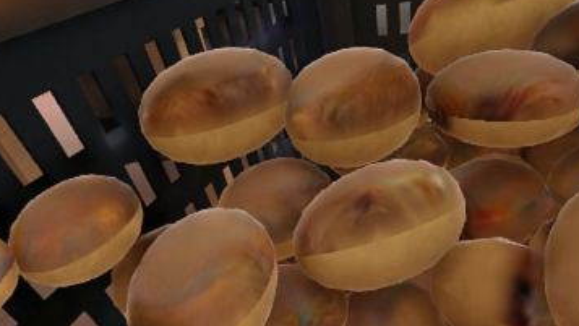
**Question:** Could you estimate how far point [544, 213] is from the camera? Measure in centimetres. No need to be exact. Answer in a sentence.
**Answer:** From where the picture was taken, point [544, 213] is about 16 centimetres away.

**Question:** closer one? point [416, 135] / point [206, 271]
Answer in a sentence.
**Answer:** Between point [416, 135] and point [206, 271], the one more in the foreground is point [206, 271].

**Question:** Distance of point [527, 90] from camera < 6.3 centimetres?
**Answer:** no

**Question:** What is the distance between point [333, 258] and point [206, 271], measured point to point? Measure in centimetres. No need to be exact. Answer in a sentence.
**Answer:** The direct distance between point [333, 258] and point [206, 271] works out to 4 centimetres.

